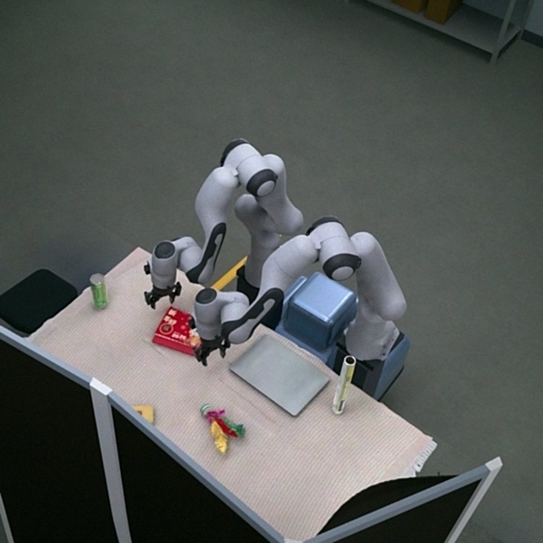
The green can @ (101,291) sits 293 cm from the camera.
From the camera's viewpoint, the farther of the grey laptop @ (283,378) and pixel (9,402) is the grey laptop @ (283,378).
The distance between the camera and pixel (292,310) comes out to 310 cm.
Measured from the camera, the wrap roll @ (340,396) is 271 cm away.
The z-distance from the camera to the feather shuttlecock @ (207,411) is 272 cm.
From where the picture was taken, pixel (357,437) is about 274 cm away.
The distance between the lens and pixel (76,387) is 167 cm.
